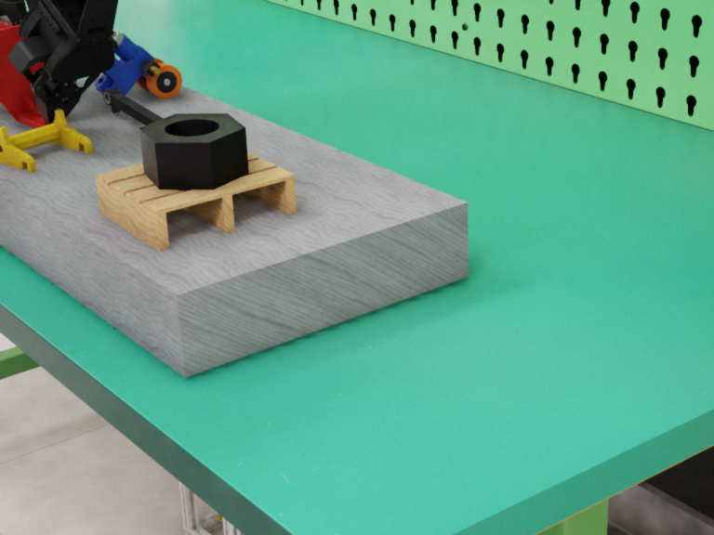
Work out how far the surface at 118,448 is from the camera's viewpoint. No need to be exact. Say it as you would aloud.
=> Two hundred sixty-four centimetres.
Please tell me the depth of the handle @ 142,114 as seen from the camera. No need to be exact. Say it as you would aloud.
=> One hundred fifty centimetres.
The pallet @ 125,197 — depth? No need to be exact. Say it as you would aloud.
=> One hundred twenty-two centimetres.
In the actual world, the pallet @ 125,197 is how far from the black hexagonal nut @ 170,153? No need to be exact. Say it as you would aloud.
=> Six centimetres.
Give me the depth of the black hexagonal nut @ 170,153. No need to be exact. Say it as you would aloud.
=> One hundred twenty-one centimetres.
